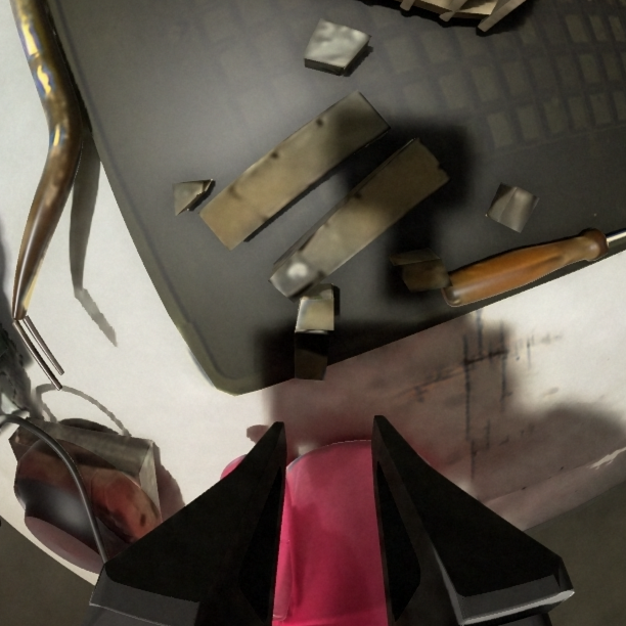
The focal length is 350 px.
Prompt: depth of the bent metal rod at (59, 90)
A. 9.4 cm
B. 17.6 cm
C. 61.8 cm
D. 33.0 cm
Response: A

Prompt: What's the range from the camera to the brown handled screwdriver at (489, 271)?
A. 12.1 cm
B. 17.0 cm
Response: A

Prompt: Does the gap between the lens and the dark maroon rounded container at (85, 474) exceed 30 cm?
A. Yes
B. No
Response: B

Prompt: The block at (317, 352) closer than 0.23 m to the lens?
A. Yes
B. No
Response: A

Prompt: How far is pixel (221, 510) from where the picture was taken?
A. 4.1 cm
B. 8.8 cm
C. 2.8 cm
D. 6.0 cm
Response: D

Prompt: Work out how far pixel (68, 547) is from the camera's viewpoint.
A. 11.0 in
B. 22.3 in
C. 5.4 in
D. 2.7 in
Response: C

